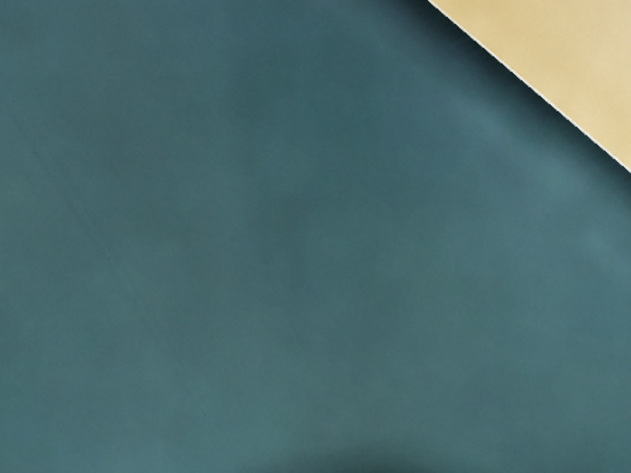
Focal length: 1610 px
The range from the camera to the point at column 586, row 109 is sixteen centimetres.
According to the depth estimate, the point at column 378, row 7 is seventeen centimetres from the camera.
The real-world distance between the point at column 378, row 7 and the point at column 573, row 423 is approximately five centimetres.
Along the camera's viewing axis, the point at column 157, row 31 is seventeen centimetres out.
